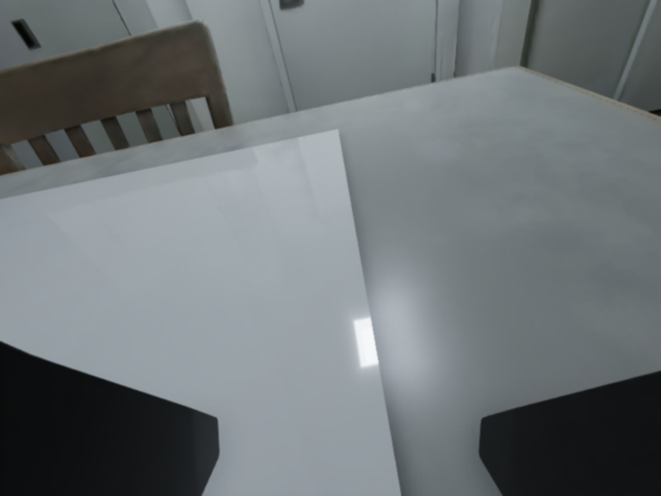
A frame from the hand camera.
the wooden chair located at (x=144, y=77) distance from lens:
493 mm
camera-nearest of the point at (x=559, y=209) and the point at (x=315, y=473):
The point at (x=315, y=473)
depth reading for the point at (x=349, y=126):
362 mm
